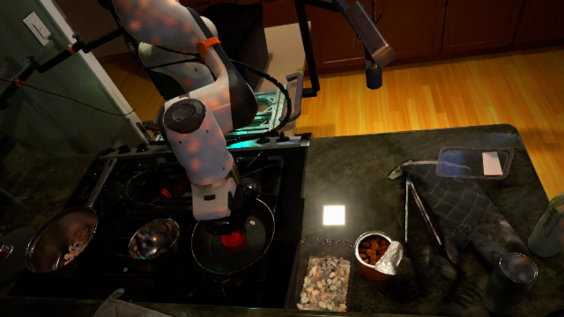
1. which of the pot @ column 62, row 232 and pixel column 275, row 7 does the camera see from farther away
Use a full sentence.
Of the two, the pot @ column 62, row 232 and pixel column 275, row 7, the farther is pixel column 275, row 7.
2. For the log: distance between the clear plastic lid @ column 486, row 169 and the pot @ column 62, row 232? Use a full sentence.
The actual distance between the clear plastic lid @ column 486, row 169 and the pot @ column 62, row 232 is close to 1096 mm.
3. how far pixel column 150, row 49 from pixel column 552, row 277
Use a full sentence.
The real-world distance between pixel column 150, row 49 and pixel column 552, row 277 is approximately 1146 mm.
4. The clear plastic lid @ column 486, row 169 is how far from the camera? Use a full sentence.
In this image, the depth of the clear plastic lid @ column 486, row 169 is roughly 837 mm.
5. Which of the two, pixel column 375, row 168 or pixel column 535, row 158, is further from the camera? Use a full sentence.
Between pixel column 375, row 168 and pixel column 535, row 158, the object deeper in the scene is pixel column 535, row 158.
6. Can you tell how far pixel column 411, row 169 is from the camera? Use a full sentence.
The distance from the camera to pixel column 411, row 169 is 901 mm.
